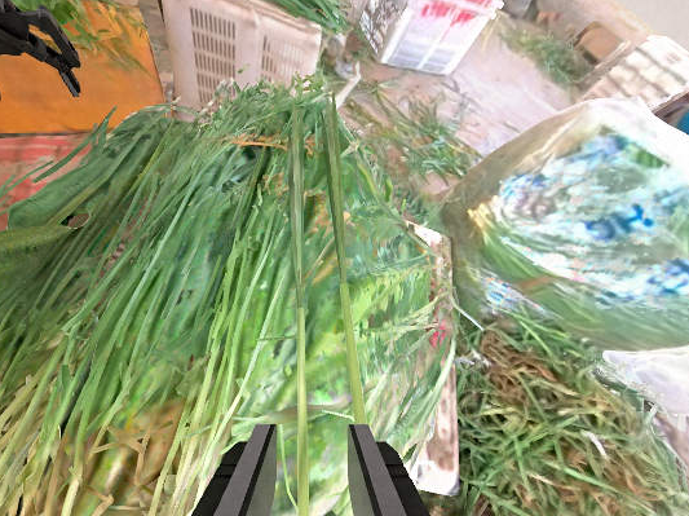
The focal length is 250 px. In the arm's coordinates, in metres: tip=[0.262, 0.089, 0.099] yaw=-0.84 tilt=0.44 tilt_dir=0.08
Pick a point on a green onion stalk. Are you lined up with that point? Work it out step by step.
Green onion stalk: at (299, 259)
Where the gripper would land: (279, 428)
Offset right in the picture ≈ 0.006 m
Offset up in the picture ≈ 0.103 m
Picture right, in the arm's axes = (cos(yaw), sin(yaw)) = (cos(-0.84), sin(-0.84)) = (0.667, -0.745)
Picture up, in the arm's axes = (-sin(yaw), cos(yaw)) = (0.745, 0.667)
Move = offset right × picture right + offset up × picture up = 0.006 × (0.667, -0.745) + 0.103 × (0.745, 0.667) = (0.081, 0.064) m
Goal = tip + move = (0.262, 0.089) + (0.081, 0.064) = (0.343, 0.153) m
Distance to move = √(0.081² + 0.064²) = 0.103 m
Lined up (within 0.02 m)? 0.103 ≥ 0.02, so no
